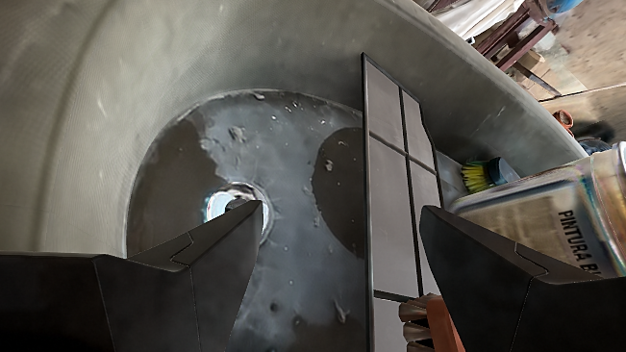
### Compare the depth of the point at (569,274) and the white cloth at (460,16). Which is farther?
The white cloth at (460,16)

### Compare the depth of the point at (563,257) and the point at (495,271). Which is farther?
The point at (563,257)

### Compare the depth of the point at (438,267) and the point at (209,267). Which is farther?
The point at (438,267)

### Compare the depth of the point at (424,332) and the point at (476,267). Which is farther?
The point at (424,332)

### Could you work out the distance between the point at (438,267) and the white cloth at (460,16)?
About 137.5 centimetres

